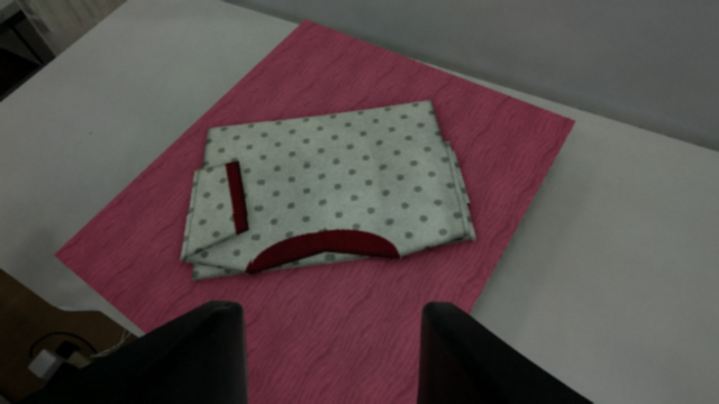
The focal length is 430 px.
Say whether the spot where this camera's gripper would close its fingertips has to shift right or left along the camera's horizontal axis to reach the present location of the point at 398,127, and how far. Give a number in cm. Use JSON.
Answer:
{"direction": "right", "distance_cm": 5.3}

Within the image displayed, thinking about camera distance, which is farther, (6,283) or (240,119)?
(6,283)

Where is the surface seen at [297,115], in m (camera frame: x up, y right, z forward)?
(0.116, -0.083, 0.572)

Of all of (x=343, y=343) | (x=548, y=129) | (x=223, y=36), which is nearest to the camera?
(x=343, y=343)

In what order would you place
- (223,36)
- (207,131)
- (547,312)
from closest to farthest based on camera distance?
1. (547,312)
2. (207,131)
3. (223,36)

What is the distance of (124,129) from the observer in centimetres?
69.4

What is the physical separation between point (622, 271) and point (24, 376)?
1.551 metres

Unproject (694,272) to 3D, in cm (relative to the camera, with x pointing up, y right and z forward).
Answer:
(-8.1, 38.8, 49.5)

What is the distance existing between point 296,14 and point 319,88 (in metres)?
0.296

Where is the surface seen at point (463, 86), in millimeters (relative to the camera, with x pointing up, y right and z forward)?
(154, 139, 571)

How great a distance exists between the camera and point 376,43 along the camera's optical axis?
76.1 cm

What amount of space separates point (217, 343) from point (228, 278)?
419 millimetres

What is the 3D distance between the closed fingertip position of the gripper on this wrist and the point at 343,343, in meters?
0.352

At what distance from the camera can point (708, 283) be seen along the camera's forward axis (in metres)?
0.487

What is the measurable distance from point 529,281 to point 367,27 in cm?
49.7

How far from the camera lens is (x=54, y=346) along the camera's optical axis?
4.233ft

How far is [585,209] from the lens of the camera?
1.799 feet

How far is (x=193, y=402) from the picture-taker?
5.4cm

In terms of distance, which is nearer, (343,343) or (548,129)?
(343,343)

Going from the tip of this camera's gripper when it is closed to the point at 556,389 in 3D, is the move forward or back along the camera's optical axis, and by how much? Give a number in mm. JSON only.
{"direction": "back", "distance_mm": 35}

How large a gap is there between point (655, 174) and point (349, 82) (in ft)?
1.396

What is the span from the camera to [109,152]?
672 mm

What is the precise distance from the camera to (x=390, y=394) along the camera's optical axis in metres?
0.386

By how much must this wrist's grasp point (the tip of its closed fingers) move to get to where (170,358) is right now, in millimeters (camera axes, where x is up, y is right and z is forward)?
(8, -17, -29)

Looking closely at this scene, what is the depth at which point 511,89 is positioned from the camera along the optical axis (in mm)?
665

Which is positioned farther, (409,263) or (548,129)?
(548,129)

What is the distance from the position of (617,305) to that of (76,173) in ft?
2.494
